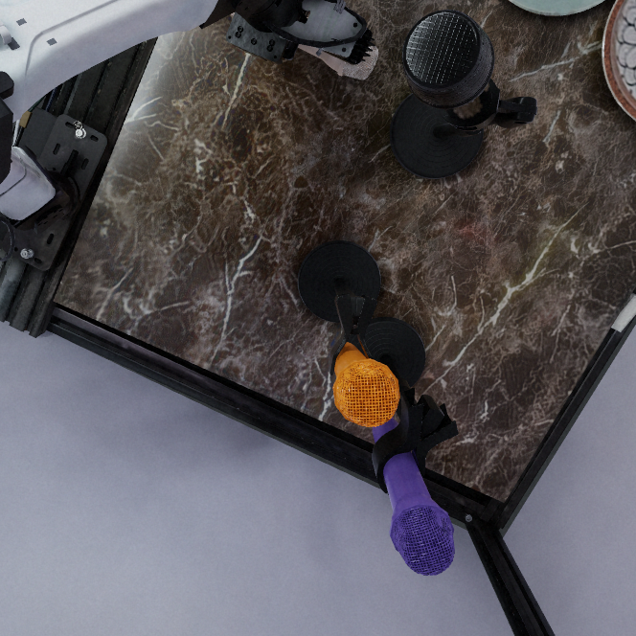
> closer one? pixel (x=473, y=274) / the black microphone near (x=459, y=50)
Use a full sentence.
Between pixel (x=473, y=274) and the black microphone near (x=459, y=50), the one that comes first in depth is the black microphone near (x=459, y=50).
> closer one? the purple microphone near (x=413, y=536) / pixel (x=118, y=86)
Use a full sentence.
Between the purple microphone near (x=413, y=536) and pixel (x=118, y=86), the one that comes first in depth is the purple microphone near (x=413, y=536).
> closer one? the orange microphone near (x=362, y=393) / pixel (x=221, y=451)
Use a full sentence.
Between the orange microphone near (x=362, y=393) and pixel (x=221, y=451), the one that comes first in depth is the orange microphone near (x=362, y=393).
> closer one? pixel (x=307, y=214) / pixel (x=321, y=616)
Use a full sentence.
Between pixel (x=307, y=214) and pixel (x=321, y=616), the one that comes first in depth is pixel (x=321, y=616).
> What is the distance between the camera and pixel (x=458, y=262), in inches? Use a full sentence.
From where the picture was taken, pixel (x=458, y=262) is about 29.8 inches away.
> What is the distance between pixel (x=458, y=262) and the black microphone near (x=459, y=50), measured point to point, in inches? Use a full sentence.
The distance of pixel (x=458, y=262) from the black microphone near (x=459, y=50) is about 20.3 inches.
